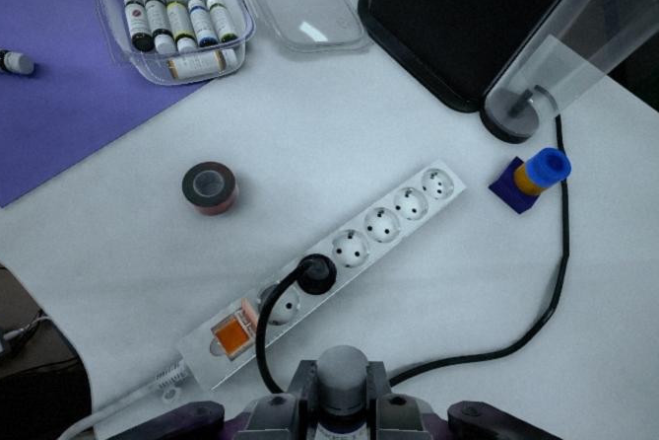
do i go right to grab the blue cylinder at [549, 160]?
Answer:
yes
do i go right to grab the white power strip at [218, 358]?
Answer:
no
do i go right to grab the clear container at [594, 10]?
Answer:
yes
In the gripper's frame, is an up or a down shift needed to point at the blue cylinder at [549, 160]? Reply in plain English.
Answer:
To aim directly at the blue cylinder at [549, 160], the end effector must shift, in its own frame, up.
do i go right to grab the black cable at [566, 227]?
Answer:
yes
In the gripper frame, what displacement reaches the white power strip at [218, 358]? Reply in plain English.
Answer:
In the end effector's own frame, reaching the white power strip at [218, 358] takes a move of 4.1 inches left, 1.3 inches down and 5.6 inches forward.
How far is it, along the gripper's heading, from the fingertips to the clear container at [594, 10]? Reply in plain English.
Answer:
Ignoring sideways offset, the clear container at [594, 10] is ahead of the fingertips along the approach axis by 5.1 inches.
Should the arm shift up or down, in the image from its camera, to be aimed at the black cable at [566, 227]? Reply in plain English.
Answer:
For the fingers to point right at the black cable at [566, 227], the wrist-cam view says move up.
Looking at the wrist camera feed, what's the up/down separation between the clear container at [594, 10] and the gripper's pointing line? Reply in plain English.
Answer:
In the wrist view, the vertical jog that puts the tool tip in line with the clear container at [594, 10] is 10.5 inches up.
